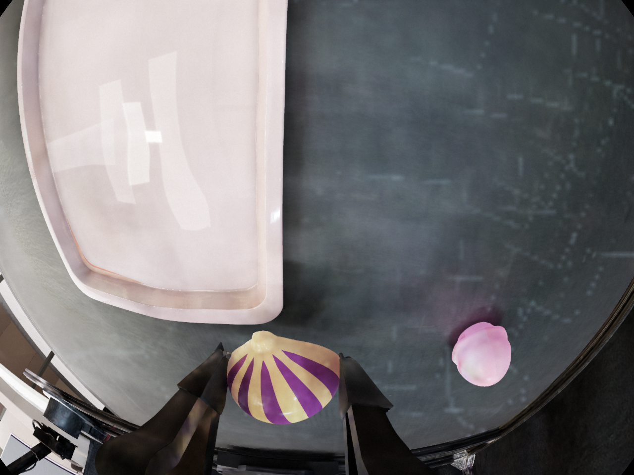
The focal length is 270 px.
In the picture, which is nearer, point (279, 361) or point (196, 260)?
point (279, 361)

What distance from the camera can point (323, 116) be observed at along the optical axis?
93mm

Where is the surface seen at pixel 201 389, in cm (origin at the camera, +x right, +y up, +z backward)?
(-4.4, -5.8, -8.3)

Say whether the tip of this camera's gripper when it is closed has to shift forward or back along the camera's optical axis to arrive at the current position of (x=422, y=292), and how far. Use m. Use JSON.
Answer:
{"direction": "forward", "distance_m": 0.021}

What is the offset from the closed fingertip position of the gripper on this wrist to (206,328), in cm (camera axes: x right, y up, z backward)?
(-5.6, -0.1, -3.9)

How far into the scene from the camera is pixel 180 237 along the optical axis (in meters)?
0.115

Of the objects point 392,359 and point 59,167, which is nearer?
point 59,167

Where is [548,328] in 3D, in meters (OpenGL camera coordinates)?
(0.211, -0.083, -0.168)

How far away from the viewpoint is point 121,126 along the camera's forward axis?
0.285 ft

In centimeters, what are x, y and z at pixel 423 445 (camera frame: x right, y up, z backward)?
(17.8, -34.9, -32.5)

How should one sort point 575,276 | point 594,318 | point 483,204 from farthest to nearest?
point 594,318 → point 575,276 → point 483,204

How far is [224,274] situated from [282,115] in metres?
0.082

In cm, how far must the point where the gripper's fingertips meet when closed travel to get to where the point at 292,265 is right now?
4.6

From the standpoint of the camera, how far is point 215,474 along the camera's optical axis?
0.449 metres

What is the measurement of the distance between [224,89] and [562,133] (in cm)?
16.0

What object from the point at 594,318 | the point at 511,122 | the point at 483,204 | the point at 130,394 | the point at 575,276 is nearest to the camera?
the point at 511,122

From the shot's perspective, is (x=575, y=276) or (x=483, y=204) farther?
(x=575, y=276)

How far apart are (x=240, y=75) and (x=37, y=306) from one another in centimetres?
31.0

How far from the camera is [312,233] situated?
118mm

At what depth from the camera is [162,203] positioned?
4.19 inches

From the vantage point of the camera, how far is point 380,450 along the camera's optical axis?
2.32 inches

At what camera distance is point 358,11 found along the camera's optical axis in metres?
0.071

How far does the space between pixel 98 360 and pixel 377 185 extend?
322 millimetres

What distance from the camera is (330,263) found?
127mm

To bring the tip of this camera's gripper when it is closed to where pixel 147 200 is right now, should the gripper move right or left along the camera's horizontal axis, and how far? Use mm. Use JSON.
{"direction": "left", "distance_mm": 63}

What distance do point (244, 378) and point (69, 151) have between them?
143 millimetres

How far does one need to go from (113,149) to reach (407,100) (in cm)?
12.8
